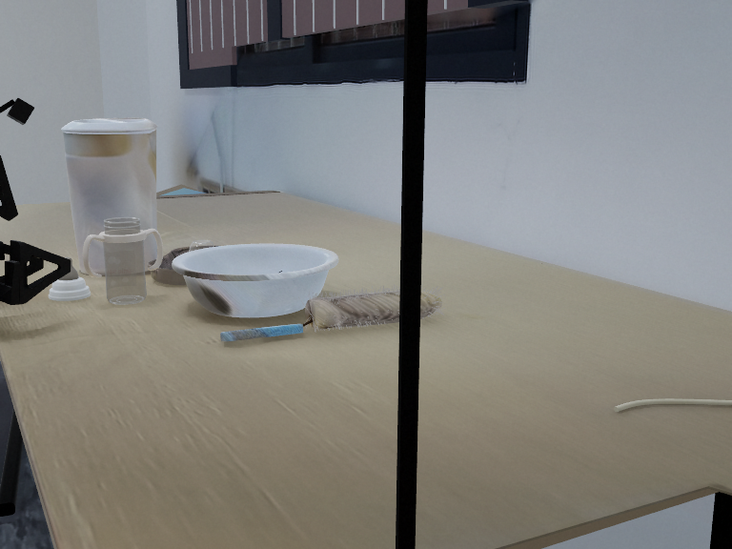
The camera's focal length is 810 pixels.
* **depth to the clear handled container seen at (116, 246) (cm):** 98.6
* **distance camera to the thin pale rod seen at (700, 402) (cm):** 67.6
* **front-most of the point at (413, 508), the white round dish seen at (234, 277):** point at (413, 508)
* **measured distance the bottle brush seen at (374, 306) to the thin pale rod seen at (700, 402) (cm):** 35.5
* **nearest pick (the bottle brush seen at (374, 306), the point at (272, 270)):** bottle brush seen at (374, 306)
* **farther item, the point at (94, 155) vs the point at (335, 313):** point at (94, 155)
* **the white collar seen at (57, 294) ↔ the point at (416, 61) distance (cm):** 81.7
